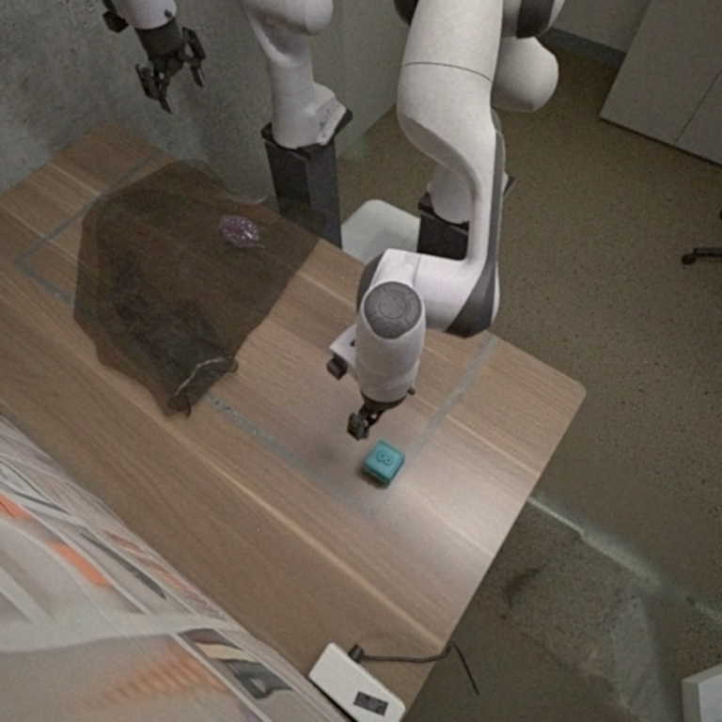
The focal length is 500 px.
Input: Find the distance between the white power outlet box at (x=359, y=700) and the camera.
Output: 73.1 cm
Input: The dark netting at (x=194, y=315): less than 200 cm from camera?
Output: Yes
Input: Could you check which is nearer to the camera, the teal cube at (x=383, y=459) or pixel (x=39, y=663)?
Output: Pixel (x=39, y=663)
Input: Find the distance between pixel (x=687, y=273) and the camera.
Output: 219.7 cm
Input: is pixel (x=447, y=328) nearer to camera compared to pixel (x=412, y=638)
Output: Yes
